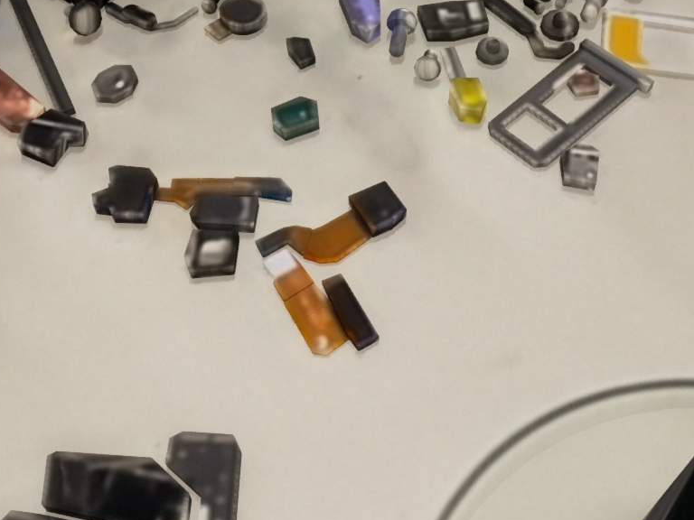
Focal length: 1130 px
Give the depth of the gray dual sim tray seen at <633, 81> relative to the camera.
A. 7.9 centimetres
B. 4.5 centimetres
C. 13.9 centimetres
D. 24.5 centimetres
D.
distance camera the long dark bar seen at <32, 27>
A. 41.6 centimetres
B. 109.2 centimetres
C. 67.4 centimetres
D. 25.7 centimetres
D.
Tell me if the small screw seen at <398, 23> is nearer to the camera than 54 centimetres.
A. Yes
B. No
A.
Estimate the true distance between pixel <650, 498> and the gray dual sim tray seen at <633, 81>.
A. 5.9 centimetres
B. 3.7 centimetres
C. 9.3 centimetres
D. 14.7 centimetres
C.
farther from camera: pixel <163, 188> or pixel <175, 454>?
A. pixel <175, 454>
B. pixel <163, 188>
B.
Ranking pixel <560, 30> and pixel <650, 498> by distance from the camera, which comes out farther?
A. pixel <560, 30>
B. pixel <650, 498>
A.
